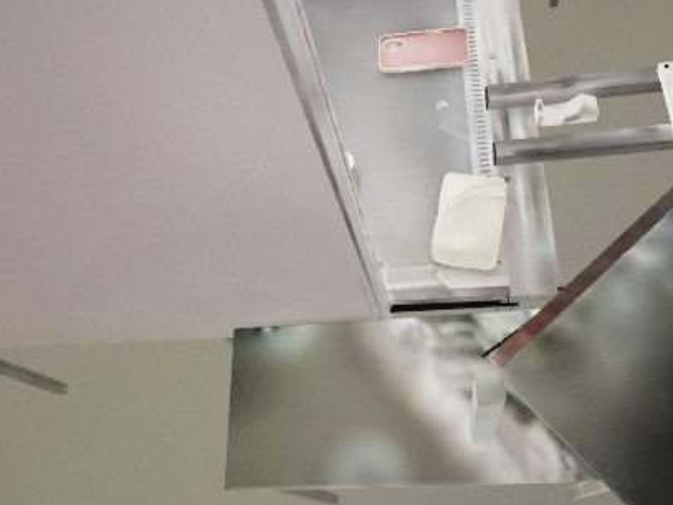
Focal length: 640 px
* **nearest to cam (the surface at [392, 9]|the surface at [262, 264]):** the surface at [262, 264]
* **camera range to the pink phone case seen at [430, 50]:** 116.8cm
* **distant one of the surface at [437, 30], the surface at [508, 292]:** the surface at [437, 30]
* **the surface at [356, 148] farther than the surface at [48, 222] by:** 40.8cm
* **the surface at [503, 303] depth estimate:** 100.6cm
